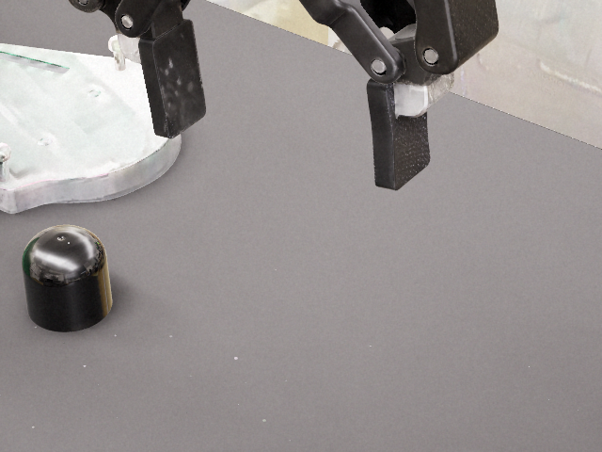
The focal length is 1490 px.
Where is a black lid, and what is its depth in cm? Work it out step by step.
Location: (73, 297)
Opposite edges: (59, 225), (73, 331)
Apparent span = sqrt((73 - 59)^2 + (331 - 225)^2) = 107 px
Real span ≈ 6.6 cm
Depth = focal length * real span / apparent span = 1490 * 6.6 / 107 = 91.9 cm
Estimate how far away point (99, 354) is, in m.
0.901
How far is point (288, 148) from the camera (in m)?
1.079
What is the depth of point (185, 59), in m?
0.514
